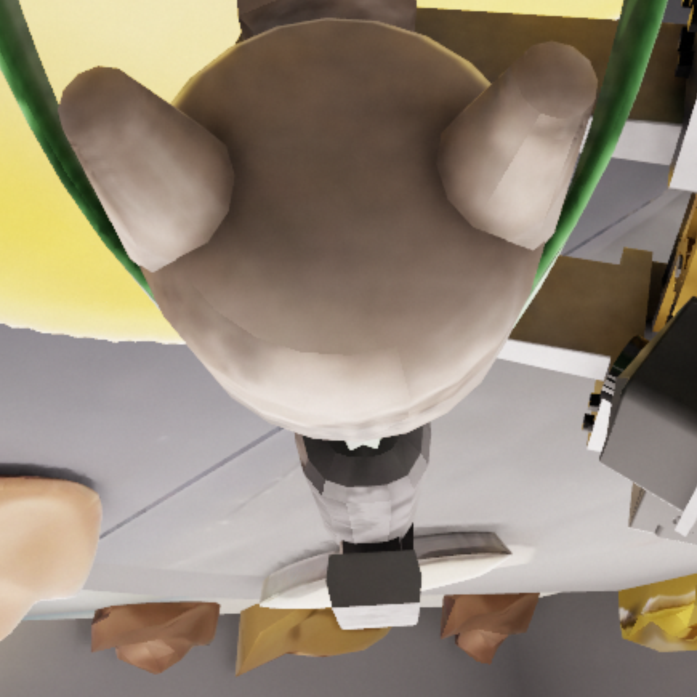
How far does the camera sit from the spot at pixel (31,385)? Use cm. About 112.5 cm.
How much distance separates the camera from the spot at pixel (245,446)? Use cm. About 147.7 cm.
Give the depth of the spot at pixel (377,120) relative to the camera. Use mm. About 81 mm.
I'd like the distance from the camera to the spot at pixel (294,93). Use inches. About 3.3 in.
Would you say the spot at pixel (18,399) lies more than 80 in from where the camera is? Nope.
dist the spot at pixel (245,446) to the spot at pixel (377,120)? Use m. About 1.414 m.
